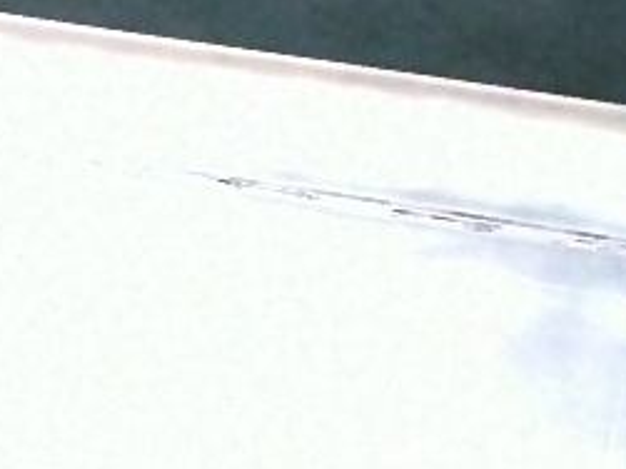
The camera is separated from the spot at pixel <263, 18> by 337 mm.
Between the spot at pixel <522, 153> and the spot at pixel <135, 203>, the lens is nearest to the spot at pixel <522, 153>.
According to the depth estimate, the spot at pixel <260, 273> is 337 mm from the camera.
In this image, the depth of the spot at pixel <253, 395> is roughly 340 mm.
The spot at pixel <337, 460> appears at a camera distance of 340 mm.
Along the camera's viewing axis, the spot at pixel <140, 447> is 342 mm out.
